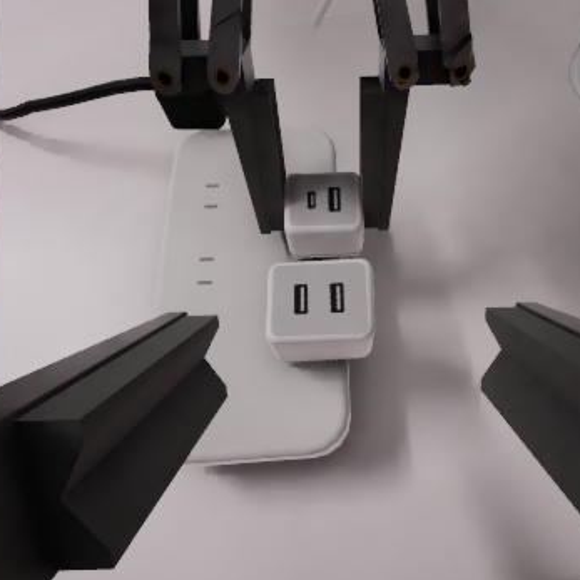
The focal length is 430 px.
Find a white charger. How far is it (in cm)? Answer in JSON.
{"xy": [336, 318], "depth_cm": 16.3}
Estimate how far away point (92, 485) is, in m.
0.06
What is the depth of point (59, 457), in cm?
5.0
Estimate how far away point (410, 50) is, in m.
0.14
